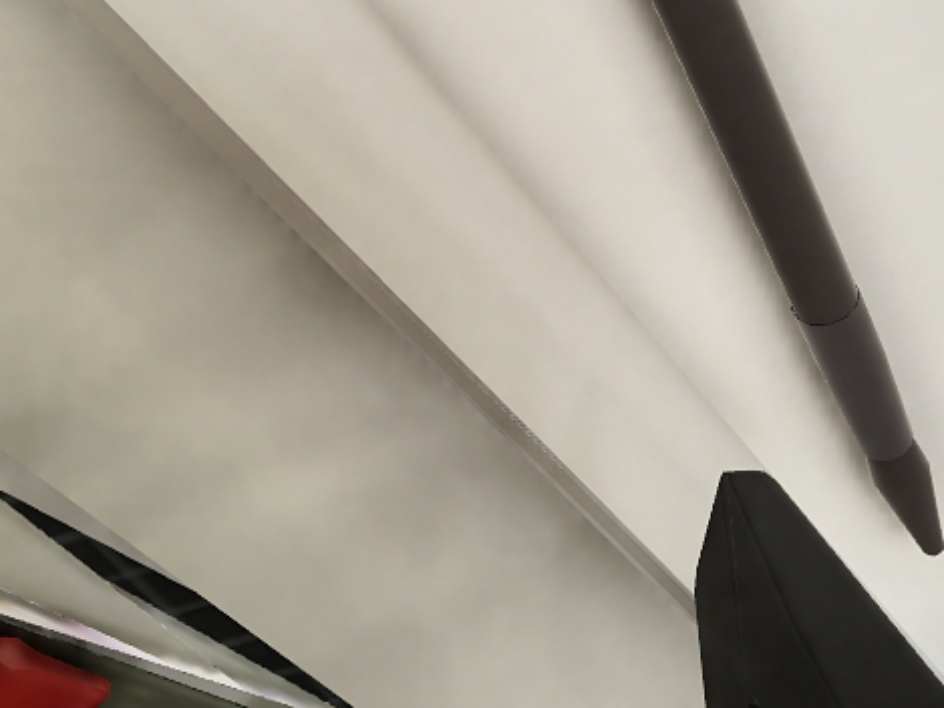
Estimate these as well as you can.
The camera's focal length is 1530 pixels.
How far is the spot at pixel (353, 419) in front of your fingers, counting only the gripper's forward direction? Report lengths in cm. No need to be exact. 4
